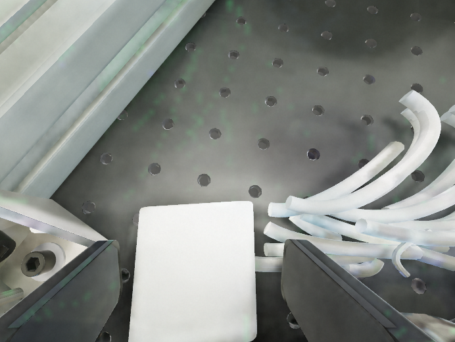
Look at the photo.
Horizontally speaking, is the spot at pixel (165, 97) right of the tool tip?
No.

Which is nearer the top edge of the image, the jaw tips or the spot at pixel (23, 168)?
The spot at pixel (23, 168).

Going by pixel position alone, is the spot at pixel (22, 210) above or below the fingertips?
Above.

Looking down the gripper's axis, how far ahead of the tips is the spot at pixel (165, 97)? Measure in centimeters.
Around 4.4 cm.

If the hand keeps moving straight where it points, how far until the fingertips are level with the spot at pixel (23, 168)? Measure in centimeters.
Around 1.5 cm.

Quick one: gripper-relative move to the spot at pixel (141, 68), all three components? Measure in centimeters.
Left: 2.9 cm, then up: 8.2 cm, then forward: 3.6 cm.

